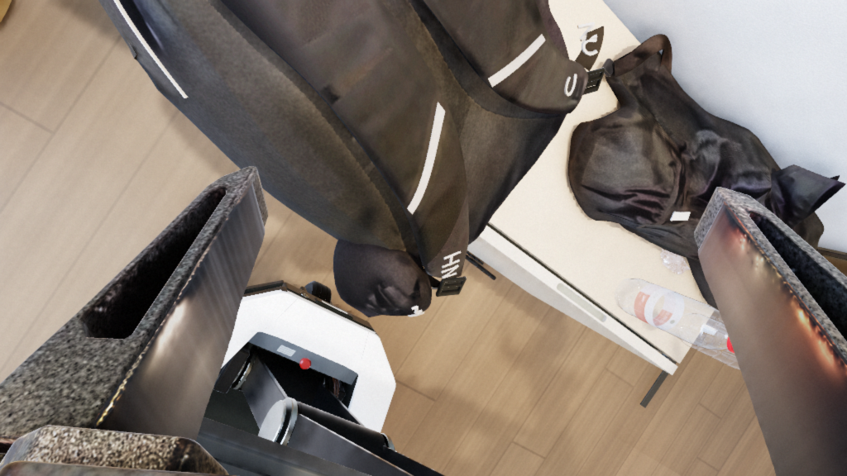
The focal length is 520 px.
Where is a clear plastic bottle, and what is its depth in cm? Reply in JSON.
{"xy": [691, 316], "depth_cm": 69.5}
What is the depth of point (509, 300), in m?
1.538
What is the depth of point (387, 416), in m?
1.477
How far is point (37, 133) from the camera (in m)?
1.052
